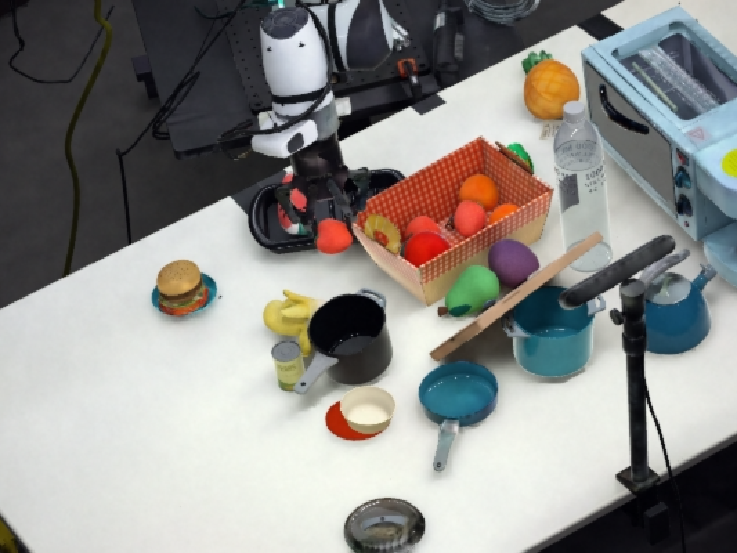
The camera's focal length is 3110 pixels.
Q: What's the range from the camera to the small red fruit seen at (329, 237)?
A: 4.47 metres
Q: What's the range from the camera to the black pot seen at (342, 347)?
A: 4.59 metres
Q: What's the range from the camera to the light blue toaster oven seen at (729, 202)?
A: 4.48 metres
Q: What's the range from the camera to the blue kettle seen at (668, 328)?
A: 4.48 metres
